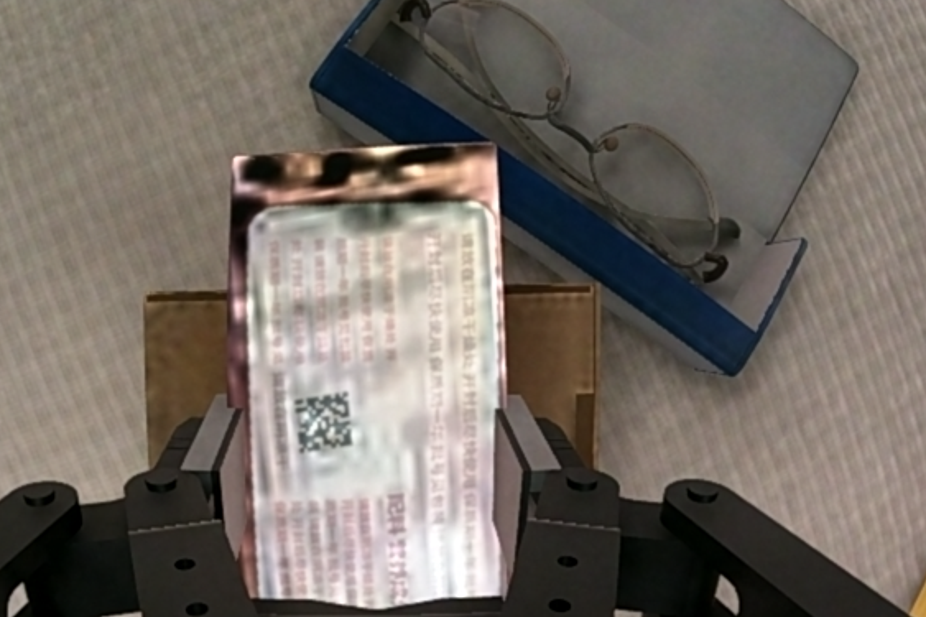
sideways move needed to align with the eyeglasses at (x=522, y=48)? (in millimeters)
right 51 mm
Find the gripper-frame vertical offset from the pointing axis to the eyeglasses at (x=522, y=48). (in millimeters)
up 87 mm
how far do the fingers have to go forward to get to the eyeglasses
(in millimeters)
about 102 mm
